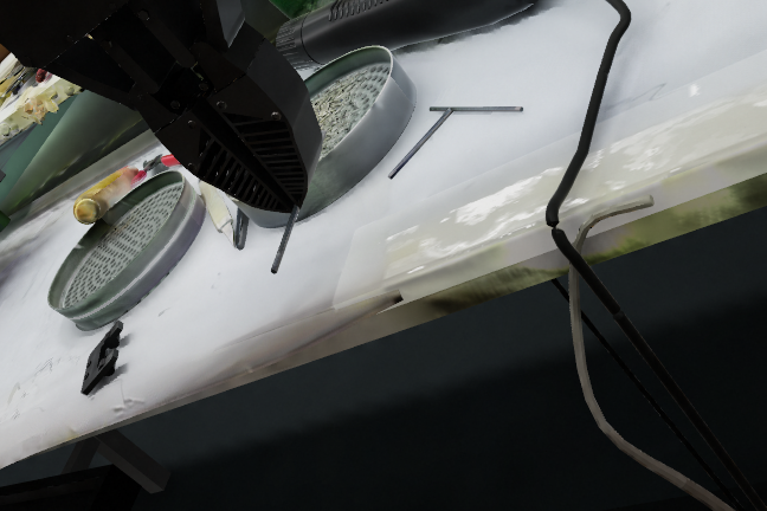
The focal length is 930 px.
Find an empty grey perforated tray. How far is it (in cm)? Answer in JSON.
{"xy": [103, 257], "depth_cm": 60.5}
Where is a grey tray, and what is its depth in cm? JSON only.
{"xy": [386, 86], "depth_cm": 45.9}
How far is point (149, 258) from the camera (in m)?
0.532
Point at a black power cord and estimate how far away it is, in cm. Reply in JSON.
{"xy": [573, 254], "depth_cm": 31.7}
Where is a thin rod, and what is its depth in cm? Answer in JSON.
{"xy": [290, 222], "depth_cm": 37.9}
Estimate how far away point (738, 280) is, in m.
1.255
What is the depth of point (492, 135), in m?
0.403
